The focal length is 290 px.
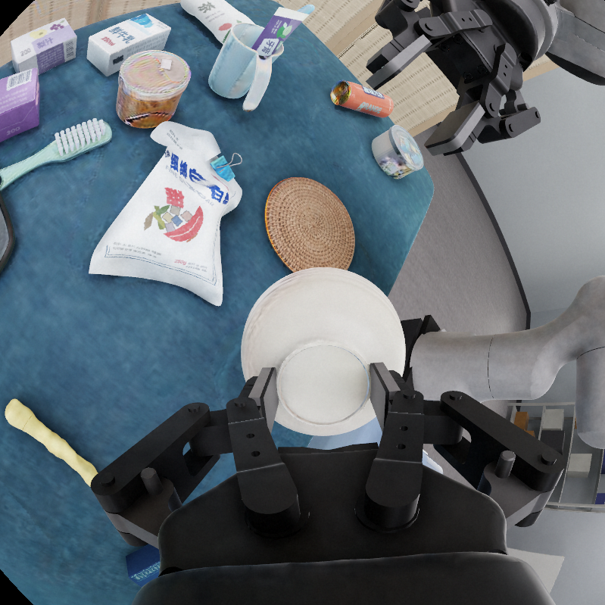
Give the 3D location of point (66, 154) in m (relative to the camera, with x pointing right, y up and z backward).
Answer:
(-0.258, 0.158, -0.206)

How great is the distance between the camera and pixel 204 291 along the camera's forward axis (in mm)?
280

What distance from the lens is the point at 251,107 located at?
321mm

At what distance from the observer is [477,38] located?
9.2 cm

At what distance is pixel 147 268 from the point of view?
0.822 ft

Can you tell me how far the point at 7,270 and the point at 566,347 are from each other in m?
0.67

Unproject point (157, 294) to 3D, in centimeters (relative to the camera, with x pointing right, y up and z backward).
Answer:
(-14.7, 0.8, -26.7)

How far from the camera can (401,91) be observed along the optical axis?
854mm

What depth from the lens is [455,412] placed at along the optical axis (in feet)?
0.29

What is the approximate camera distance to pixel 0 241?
0.537ft

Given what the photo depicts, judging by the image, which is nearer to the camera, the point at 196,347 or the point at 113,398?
the point at 113,398

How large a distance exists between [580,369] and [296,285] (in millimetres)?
401

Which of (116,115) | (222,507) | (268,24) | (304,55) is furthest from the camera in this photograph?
(304,55)

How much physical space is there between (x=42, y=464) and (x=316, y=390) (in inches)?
11.20

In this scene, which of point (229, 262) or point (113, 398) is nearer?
point (113, 398)

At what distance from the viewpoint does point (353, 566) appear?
0.02m

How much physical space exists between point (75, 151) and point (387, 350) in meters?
0.36
